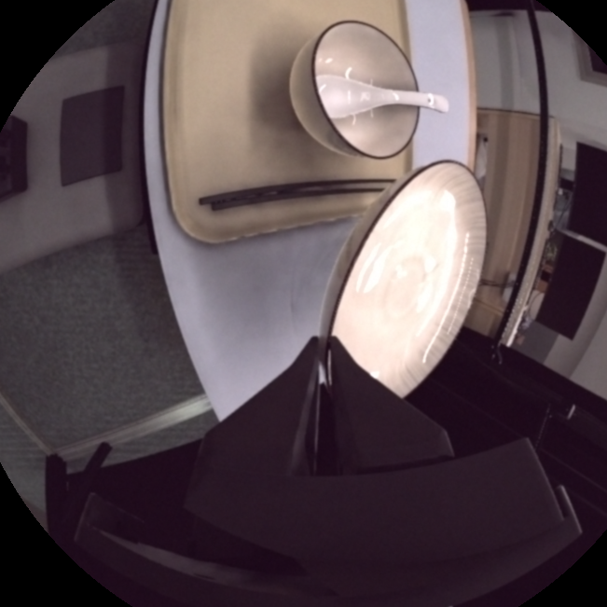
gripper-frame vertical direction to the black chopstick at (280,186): up
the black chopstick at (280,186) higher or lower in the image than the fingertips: higher
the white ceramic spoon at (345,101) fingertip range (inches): 7.8
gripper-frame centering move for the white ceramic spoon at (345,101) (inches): right 0.8 / up 5.5
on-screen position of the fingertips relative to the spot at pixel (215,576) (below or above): above
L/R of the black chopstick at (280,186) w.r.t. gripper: left
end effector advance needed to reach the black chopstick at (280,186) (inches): 4.8
